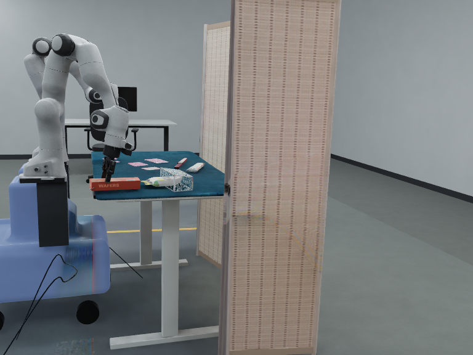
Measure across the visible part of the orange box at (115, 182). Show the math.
Real span ≈ 22.5 cm
Endpoints: (89, 184), (140, 182)
Apparent span = √((140 - 89)² + (184 - 182)²) = 51 px
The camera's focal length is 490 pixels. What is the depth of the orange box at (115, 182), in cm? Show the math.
Distance from the camera = focal length · real span / apparent span = 490 · 22.5 / 51 = 216.2 cm
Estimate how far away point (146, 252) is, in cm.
349.2
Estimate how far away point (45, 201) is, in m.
2.427
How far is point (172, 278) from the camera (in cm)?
247.5
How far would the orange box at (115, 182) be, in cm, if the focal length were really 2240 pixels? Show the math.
Distance from the camera = focal length · real span / apparent span = 2240 · 22.5 / 51 = 988.2 cm
